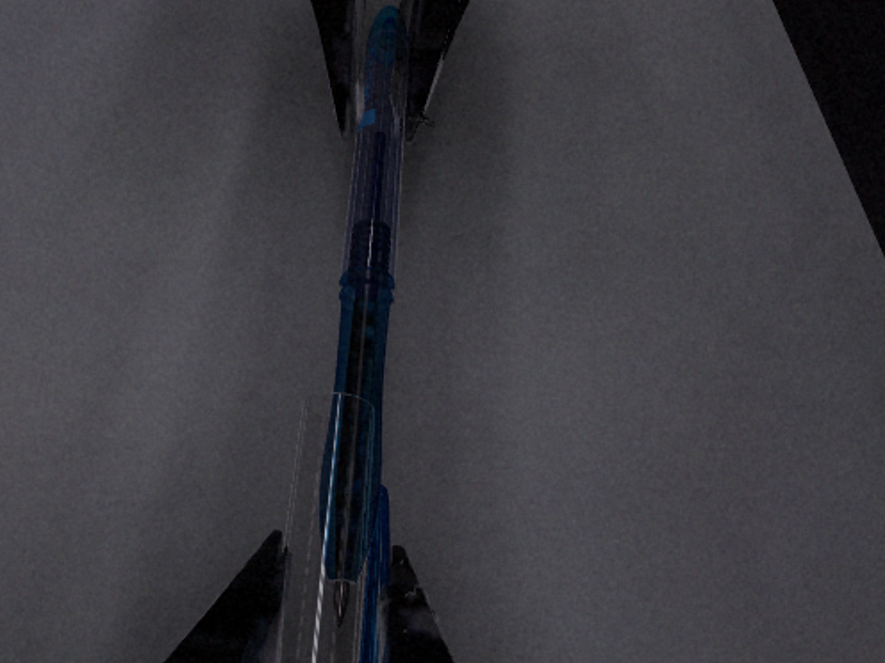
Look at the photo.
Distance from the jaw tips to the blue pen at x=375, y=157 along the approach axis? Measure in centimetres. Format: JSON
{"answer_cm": 5.6}
